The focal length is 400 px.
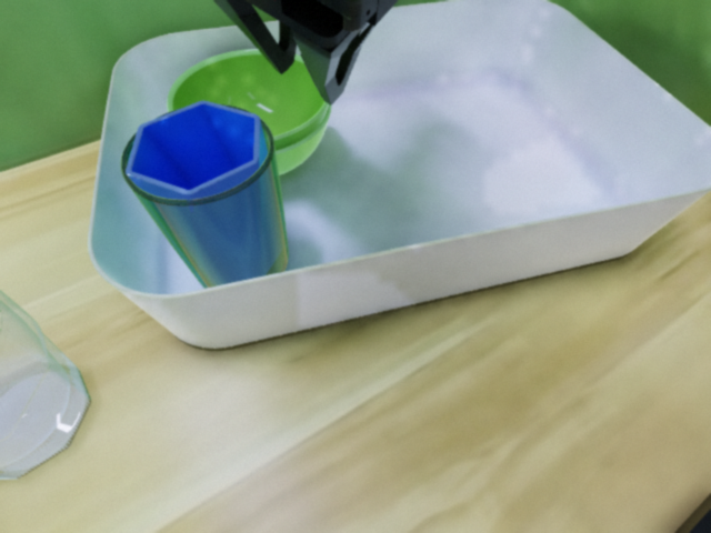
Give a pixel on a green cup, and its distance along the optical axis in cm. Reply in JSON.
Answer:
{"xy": [249, 249], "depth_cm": 21.8}

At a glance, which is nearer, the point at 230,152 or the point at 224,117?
the point at 224,117

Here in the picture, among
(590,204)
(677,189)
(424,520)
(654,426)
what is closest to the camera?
(424,520)

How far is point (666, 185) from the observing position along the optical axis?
28.3 centimetres

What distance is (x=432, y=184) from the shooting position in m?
0.328

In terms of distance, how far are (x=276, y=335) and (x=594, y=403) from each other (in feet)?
0.638

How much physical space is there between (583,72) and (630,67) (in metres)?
0.044

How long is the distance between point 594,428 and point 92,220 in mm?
296

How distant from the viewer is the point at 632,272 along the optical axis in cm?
28.4

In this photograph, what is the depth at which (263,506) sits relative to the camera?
0.201 meters

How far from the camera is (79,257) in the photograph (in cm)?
28.8

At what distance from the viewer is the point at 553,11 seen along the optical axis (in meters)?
0.354

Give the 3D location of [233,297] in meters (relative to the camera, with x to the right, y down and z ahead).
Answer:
(-0.059, 0.015, 0.192)

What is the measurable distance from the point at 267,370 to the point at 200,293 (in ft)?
0.264

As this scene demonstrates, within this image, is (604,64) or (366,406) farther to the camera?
(604,64)

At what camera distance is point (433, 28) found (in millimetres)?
367

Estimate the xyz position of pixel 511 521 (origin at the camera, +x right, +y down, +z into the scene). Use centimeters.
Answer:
(7.8, 12.8, 19.9)

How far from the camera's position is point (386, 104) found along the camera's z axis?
39.1 centimetres
